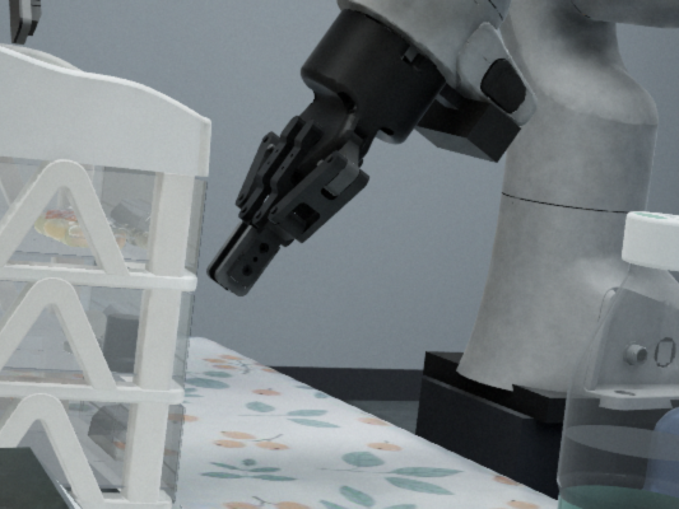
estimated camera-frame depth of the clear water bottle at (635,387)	0.83 meters
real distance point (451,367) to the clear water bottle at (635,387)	0.93 meters
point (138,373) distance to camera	1.22 meters
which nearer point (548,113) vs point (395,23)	point (395,23)
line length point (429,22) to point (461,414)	0.49 meters
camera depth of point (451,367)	1.76 meters
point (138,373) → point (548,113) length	0.55 meters
